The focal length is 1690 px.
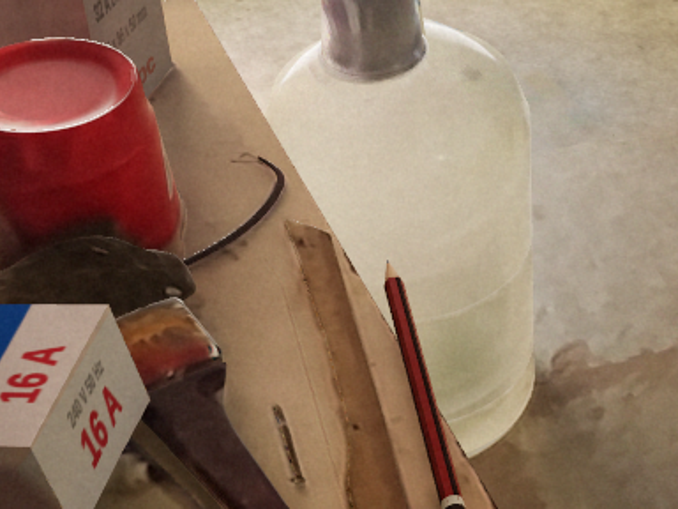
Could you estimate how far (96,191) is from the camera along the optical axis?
2.179ft

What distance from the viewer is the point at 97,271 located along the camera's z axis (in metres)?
0.645

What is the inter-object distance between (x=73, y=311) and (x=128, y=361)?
27mm

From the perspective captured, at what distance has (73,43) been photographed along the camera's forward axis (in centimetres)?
70.9

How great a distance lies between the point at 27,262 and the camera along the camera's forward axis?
668 millimetres

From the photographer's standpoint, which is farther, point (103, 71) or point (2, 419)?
point (103, 71)

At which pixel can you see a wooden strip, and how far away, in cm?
(308, 241), 70.5 cm

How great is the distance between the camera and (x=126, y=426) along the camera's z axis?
0.585 meters

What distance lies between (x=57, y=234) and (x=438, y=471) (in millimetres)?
185

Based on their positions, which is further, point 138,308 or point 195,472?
point 138,308

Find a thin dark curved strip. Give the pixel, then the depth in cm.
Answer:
(230, 237), 71.0 cm

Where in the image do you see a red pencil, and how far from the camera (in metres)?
(399, 304), 0.662 metres

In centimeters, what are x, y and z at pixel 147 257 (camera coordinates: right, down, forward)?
(-7.5, 0.1, 66.1)

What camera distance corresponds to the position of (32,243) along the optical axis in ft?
2.199

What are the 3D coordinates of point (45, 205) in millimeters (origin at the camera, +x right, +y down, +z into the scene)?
(-115, -19, 660)

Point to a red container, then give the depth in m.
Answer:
[64,149], 0.650 m

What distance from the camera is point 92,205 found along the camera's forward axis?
0.666 metres

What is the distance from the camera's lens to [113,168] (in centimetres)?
66.5

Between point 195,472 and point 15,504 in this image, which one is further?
point 195,472

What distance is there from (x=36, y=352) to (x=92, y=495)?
51 mm
